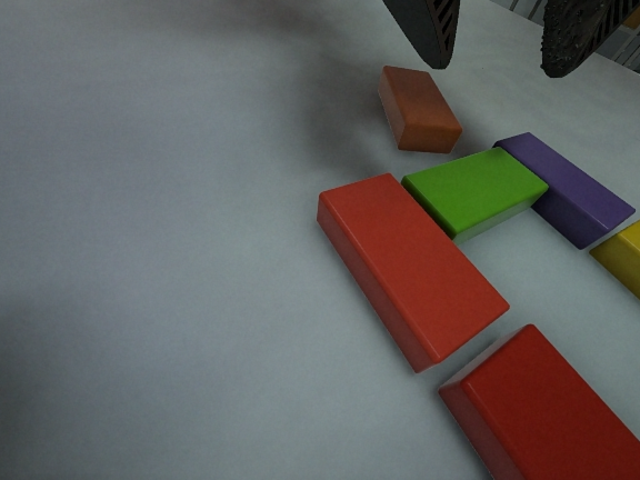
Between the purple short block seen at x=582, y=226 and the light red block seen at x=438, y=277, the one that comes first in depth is the light red block.
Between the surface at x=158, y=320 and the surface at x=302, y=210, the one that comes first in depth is the surface at x=158, y=320.
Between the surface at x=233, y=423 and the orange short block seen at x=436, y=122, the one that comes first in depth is the surface at x=233, y=423.
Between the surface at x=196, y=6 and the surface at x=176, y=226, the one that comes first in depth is the surface at x=176, y=226.
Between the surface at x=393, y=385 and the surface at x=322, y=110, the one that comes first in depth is the surface at x=393, y=385.
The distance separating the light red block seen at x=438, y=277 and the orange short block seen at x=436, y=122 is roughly 3.4 in.
